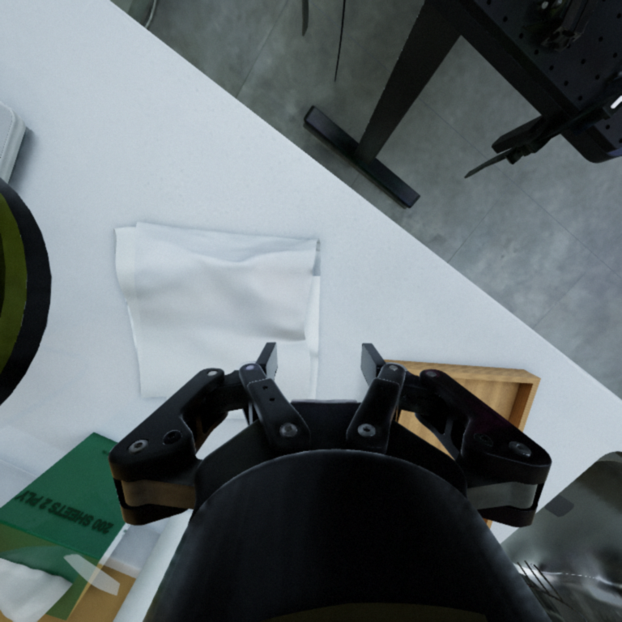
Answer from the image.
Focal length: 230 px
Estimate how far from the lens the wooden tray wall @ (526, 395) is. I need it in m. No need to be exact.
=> Relative to the camera, the wooden tray wall @ (526, 395) sits at a depth of 0.32 m.
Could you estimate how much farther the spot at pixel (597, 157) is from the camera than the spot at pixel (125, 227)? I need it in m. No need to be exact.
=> The front-to-back separation from the spot at pixel (125, 227) back to the spot at pixel (597, 157) is 0.09 m.
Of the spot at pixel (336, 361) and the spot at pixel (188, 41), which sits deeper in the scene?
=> Of the pair the spot at pixel (336, 361) and the spot at pixel (188, 41), the one farther out is the spot at pixel (188, 41).
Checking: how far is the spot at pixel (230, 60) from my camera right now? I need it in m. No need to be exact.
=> In this image, the depth of the spot at pixel (230, 60) is roughly 0.94 m.
